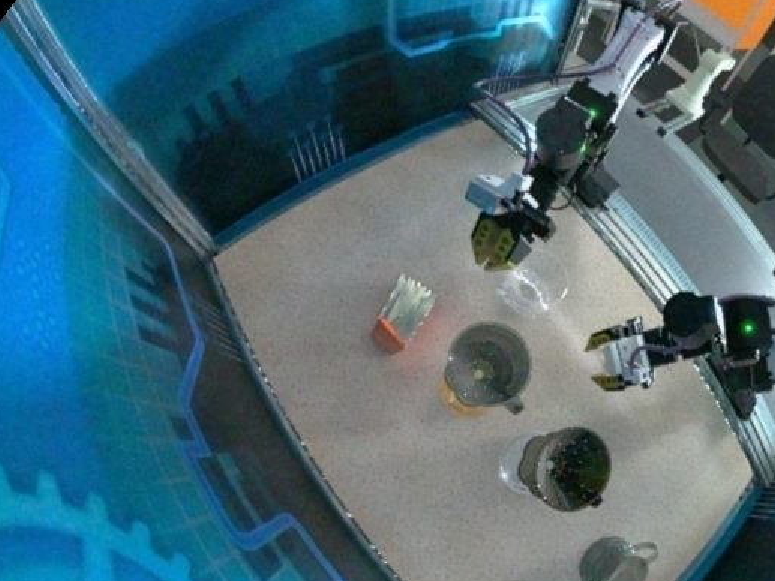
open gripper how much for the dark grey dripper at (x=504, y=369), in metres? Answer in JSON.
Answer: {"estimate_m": 0.106}
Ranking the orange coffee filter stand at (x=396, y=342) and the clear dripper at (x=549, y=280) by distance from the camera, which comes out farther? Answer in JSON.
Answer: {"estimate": "clear dripper"}
